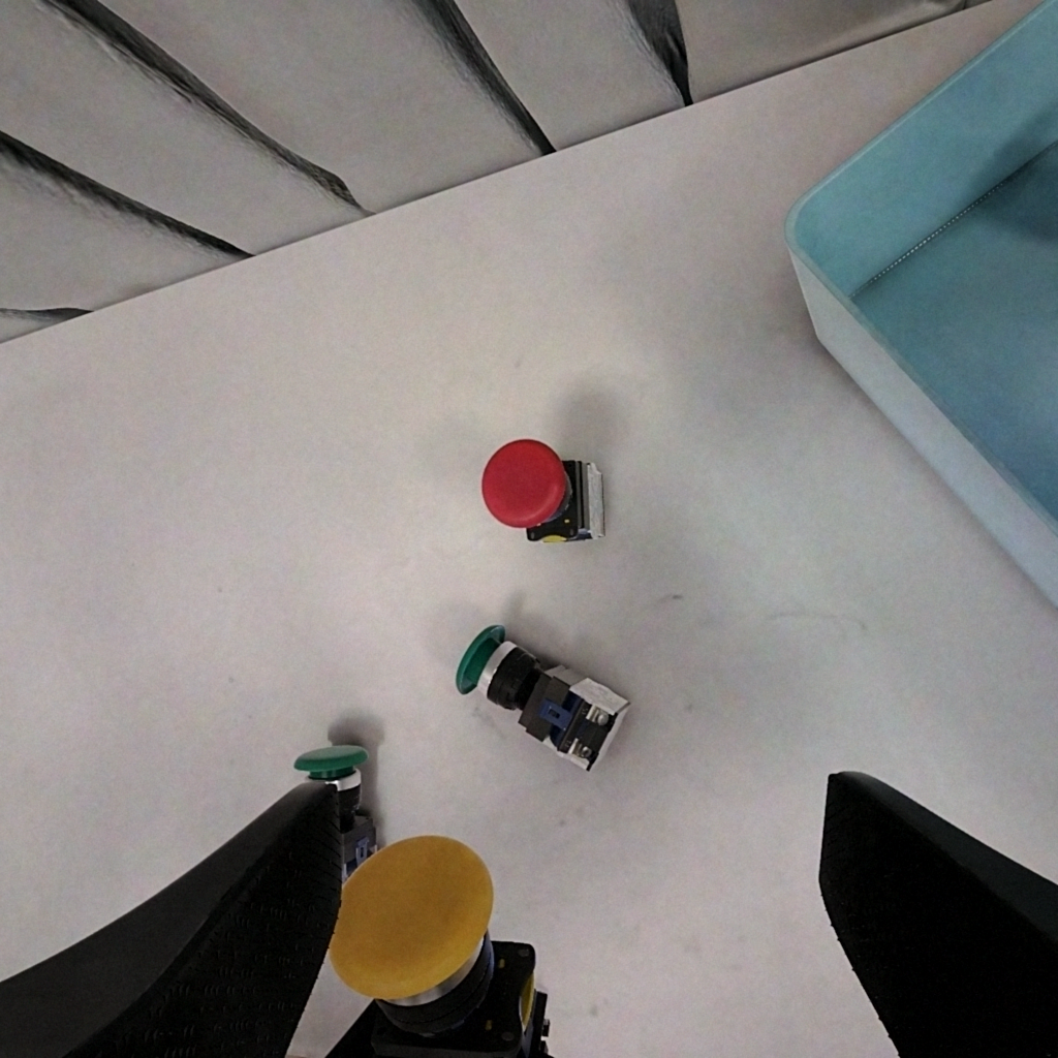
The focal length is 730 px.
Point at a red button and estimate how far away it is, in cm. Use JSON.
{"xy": [520, 487], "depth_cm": 30.6}
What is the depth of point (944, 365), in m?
0.317
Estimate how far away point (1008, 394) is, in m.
0.306
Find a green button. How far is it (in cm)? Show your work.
Location: (566, 701)
Edge pixels: (465, 652), (612, 739)
Span in the image = sqrt((612 - 465)^2 + (739 - 652)^2) = 171 px
Actual span: about 7.8 cm
Distance from the camera = focal length * actual span / span in the image = 730 * 7.8 / 171 = 33.3 cm
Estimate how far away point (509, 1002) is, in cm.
17.4
